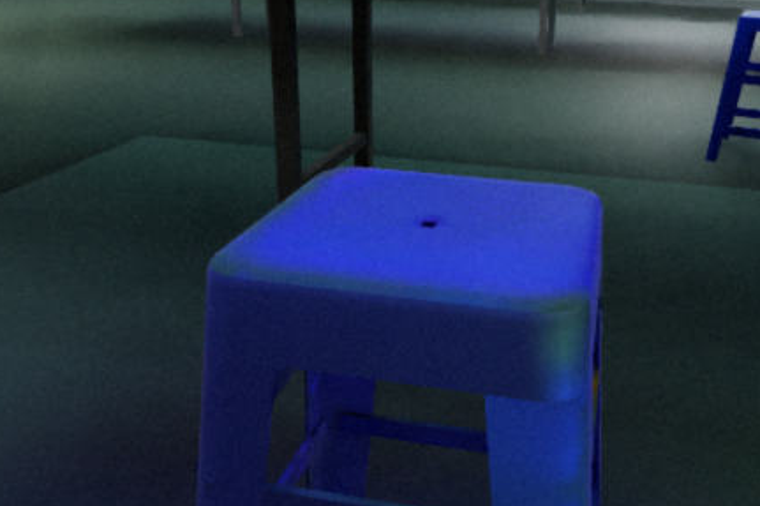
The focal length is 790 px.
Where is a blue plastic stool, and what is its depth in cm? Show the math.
Location: (328, 261)
Endpoints: (203, 352), (601, 355)
Size in the image = sqrt((601 - 203)^2 + (355 - 352)^2) = 398 px
Real size ≈ 29.1 cm
Distance = focal length * real size / size in the image = 790 * 29.1 / 398 = 57.8 cm
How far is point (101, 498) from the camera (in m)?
1.006
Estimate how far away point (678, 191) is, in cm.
225.6
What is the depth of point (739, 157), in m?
2.613
